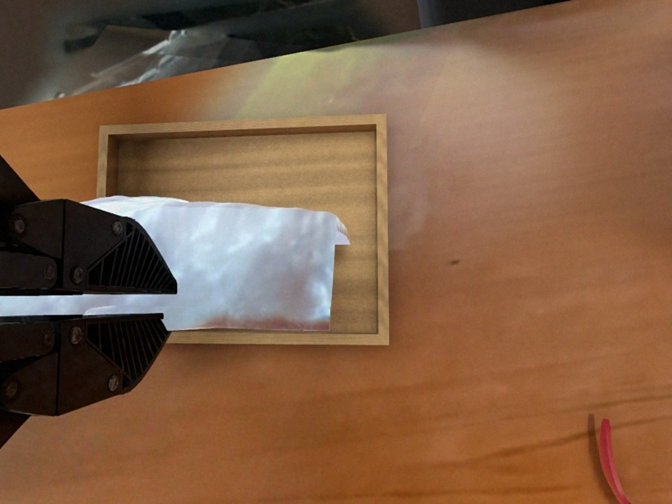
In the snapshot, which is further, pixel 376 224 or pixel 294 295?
pixel 376 224

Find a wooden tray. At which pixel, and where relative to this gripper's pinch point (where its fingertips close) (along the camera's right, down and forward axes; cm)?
(282, 125), offset (3.3, -12.9, 19.1)

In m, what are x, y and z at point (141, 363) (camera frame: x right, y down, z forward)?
(-0.067, 0.039, 0.165)

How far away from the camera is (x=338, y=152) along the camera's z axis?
39.3 cm

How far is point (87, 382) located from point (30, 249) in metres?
0.041

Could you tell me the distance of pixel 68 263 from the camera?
0.125 metres

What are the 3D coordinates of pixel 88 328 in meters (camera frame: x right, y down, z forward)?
(-0.072, 0.022, 0.138)

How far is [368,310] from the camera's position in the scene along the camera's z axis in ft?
1.244

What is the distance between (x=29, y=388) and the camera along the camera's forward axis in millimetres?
111

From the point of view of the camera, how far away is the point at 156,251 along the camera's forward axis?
0.174 metres

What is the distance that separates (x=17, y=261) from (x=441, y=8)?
1.012 meters

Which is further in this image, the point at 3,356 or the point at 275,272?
the point at 275,272

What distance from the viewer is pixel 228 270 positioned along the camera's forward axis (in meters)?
0.191

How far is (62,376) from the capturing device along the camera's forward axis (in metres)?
0.121

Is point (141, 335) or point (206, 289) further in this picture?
point (206, 289)

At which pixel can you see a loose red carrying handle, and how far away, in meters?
[614,478], 0.326 meters

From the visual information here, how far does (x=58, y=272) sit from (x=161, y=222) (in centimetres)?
7.5

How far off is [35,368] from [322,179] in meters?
0.300

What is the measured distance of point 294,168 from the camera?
1.300ft
